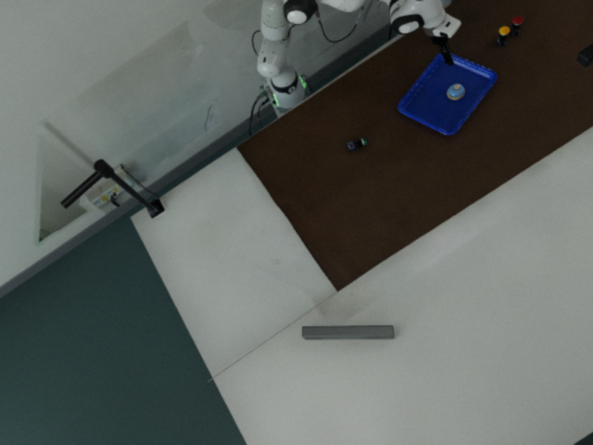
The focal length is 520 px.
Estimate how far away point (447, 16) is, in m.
1.868
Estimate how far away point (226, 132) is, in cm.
318.8
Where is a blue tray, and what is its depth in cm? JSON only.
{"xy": [424, 95], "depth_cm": 215.2}
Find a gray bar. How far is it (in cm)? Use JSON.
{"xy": [319, 335], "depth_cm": 186.5}
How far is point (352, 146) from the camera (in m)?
2.138
